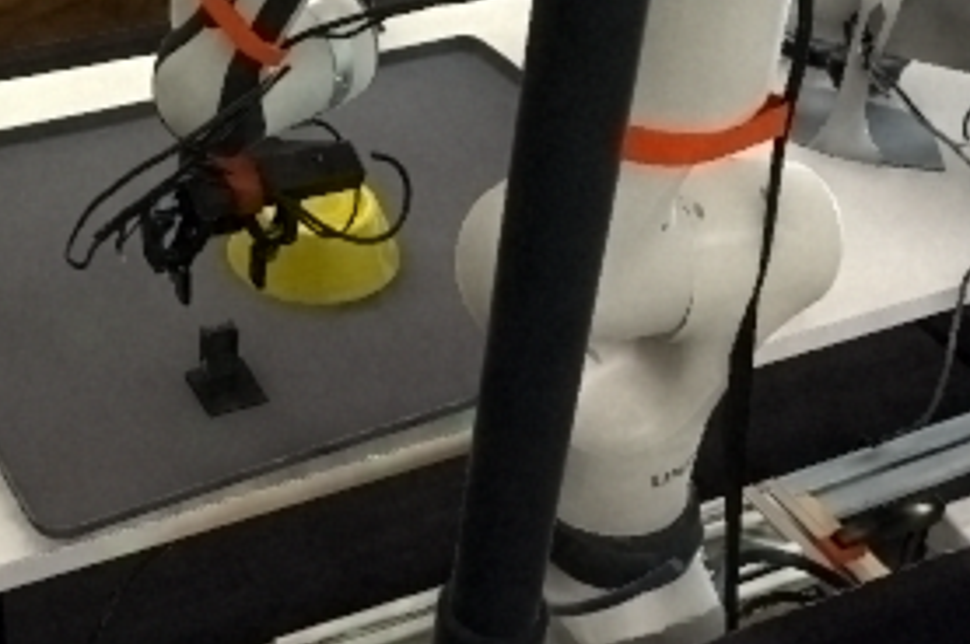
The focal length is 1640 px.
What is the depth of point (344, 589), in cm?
231.6
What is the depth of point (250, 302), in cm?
160.8
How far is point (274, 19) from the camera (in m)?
1.096
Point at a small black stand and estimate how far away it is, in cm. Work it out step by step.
Position in the image: (211, 383)
Opposite edges: (200, 325), (235, 408)
Span in pixels = √((235 − 200)² + (408 − 325)²) = 90 px
Real span ≈ 8.1 cm
Distance = focal length × real span / span in pixels = 1640 × 8.1 / 90 = 147.6 cm
